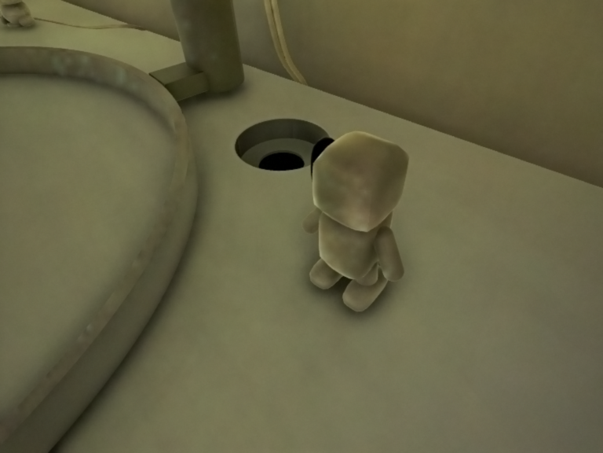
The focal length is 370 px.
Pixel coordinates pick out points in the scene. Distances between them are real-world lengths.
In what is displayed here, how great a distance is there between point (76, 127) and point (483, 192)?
11.06 inches

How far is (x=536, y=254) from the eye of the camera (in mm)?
175

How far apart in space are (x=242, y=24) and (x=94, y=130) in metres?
0.183

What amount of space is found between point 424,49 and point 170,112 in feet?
0.588

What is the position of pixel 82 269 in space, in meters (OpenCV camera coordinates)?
(-0.104, 0.020, 0.174)

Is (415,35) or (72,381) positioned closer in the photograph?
(72,381)

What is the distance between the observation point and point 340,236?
13.2 centimetres

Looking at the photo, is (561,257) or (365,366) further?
(561,257)

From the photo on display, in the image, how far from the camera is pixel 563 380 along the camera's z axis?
0.133 meters

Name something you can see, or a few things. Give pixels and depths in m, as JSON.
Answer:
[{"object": "desk toy", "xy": [352, 230], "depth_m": 0.127}]

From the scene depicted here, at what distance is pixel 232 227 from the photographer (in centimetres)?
19.2

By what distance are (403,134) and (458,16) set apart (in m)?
0.078

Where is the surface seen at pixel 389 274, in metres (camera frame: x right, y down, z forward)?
(0.032, 0.018, 0.134)

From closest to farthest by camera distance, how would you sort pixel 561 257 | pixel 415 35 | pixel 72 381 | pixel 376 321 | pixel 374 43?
pixel 72 381
pixel 376 321
pixel 561 257
pixel 415 35
pixel 374 43

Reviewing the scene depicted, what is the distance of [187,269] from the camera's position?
0.566ft

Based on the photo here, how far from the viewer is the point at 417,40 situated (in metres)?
0.257

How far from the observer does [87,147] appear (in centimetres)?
25.0

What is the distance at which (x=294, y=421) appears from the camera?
0.125 metres
